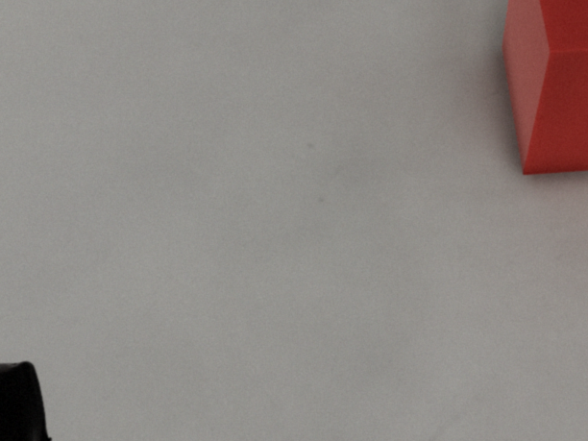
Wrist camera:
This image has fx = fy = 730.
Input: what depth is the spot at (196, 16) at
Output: Roughly 25.8cm.
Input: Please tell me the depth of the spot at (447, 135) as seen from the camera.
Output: 21.9cm.
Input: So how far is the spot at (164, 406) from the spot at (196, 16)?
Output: About 13.5cm apart.
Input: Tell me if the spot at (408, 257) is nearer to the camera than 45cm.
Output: Yes.
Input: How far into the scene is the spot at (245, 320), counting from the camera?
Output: 19.8cm.
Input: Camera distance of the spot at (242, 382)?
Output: 18.9cm, roughly.
